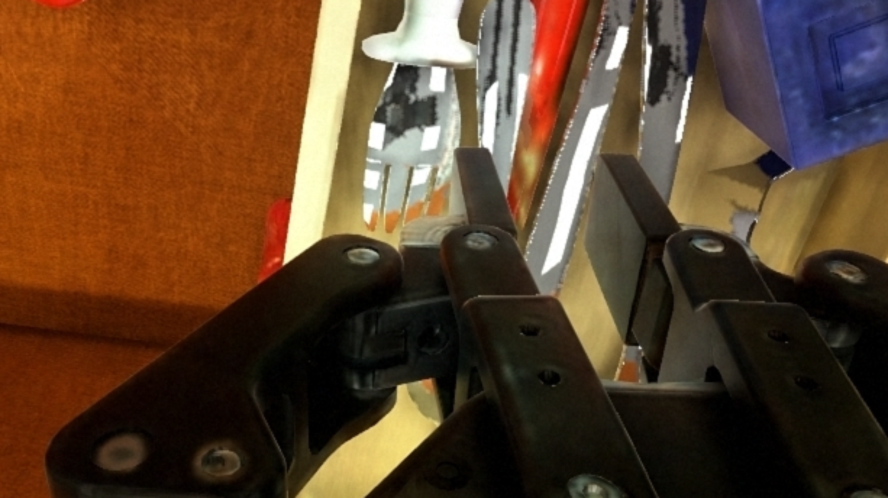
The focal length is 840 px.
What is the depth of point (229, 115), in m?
0.351
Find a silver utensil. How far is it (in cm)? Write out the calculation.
Position in the image: (675, 65)
Endpoints: (644, 7), (705, 12)
Size in pixels = sqrt((705 - 644)^2 + (12 - 7)^2) = 61 px
Physical size: about 1.4 cm
Depth = focal length * physical size / size in pixels = 840 * 1.4 / 61 = 19.3 cm
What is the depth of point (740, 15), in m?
0.184
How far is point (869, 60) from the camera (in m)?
0.174
